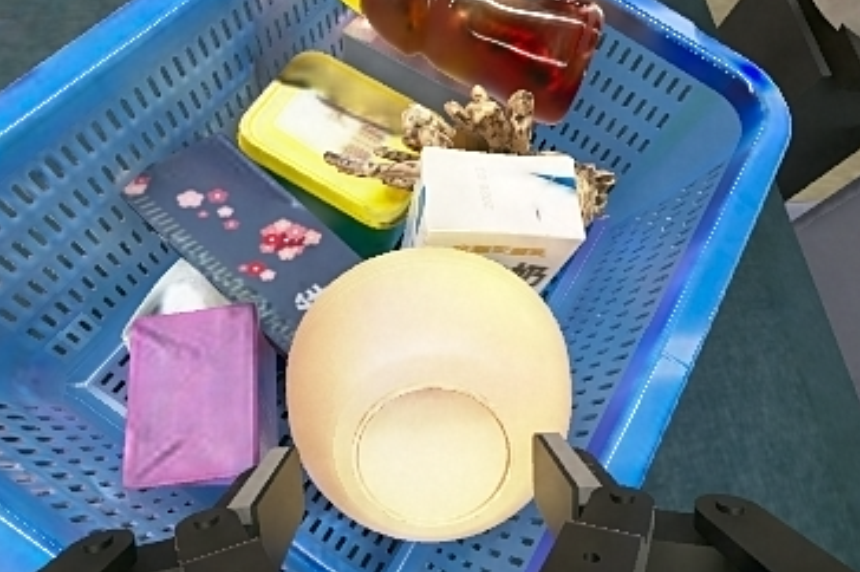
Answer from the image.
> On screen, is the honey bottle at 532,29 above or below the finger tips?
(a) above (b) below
a
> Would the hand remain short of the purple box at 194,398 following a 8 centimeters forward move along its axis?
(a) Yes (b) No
b
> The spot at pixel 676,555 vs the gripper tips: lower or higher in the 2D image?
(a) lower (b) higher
a
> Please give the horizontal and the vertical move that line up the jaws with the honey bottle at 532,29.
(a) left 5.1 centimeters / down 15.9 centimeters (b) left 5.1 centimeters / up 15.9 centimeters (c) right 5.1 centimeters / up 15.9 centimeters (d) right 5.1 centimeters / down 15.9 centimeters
c
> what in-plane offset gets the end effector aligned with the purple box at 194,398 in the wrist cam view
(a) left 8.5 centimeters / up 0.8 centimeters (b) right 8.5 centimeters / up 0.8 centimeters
a
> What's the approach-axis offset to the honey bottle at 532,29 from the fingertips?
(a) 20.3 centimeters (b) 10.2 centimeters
b
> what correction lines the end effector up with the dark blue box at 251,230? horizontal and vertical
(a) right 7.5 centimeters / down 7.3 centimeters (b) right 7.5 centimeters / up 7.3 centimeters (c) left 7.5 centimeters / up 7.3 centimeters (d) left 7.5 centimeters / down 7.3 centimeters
c
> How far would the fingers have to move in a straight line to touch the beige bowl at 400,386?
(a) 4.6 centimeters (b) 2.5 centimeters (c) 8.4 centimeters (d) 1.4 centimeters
b
